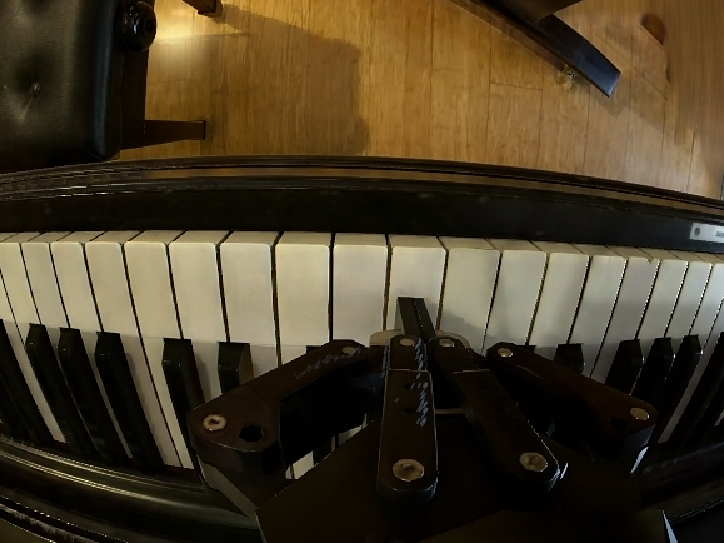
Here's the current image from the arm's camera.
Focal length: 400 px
Q1. Quick check: how far is the surface at (638, 249) from the white key at (659, 290) in meters? Return JSON.
A1. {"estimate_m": 0.026}

Q2. The white key at (659, 290) — depth in meters? Return JSON.
A2. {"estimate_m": 0.171}

Q3. Along the viewing direction, how far away is the surface at (39, 377) in meters? Return JSON.
A3. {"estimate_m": 0.174}

Q4. what depth is the surface at (405, 412) at
Measure in meters. Return JSON.
A4. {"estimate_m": 0.085}

Q5. What's the distance to the surface at (467, 227) from the camera position in meters? Return JSON.
A5. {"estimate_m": 0.178}

Q6. What distance is the surface at (104, 96) from the camera at in meters? Return JSON.
A6. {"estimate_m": 0.381}

Q7. Depth to the surface at (672, 207), please. Measure in meters. Return JSON.
A7. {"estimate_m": 0.180}

Q8. For this image, determine the depth of the surface at (126, 362). Measure in meters. Return JSON.
A8. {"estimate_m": 0.186}

